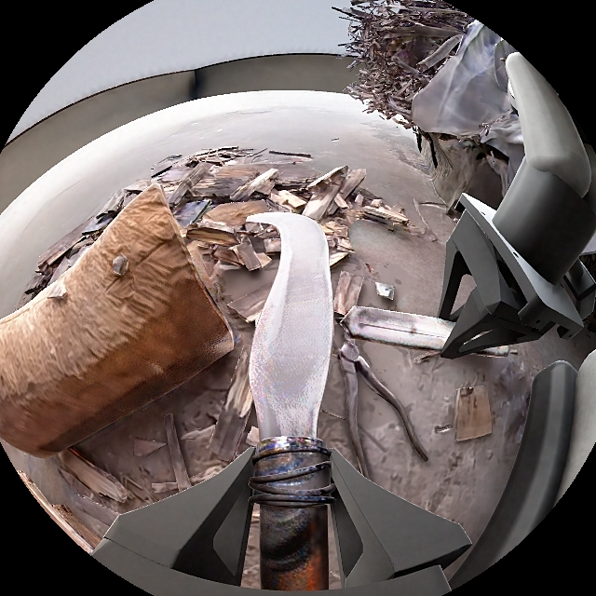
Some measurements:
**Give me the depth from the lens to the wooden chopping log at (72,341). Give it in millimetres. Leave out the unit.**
117

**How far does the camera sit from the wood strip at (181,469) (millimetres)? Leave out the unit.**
161

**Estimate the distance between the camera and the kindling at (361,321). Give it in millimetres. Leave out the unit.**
152

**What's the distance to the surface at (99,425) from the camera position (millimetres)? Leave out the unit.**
143

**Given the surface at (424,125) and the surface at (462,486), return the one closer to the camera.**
surface at (462,486)

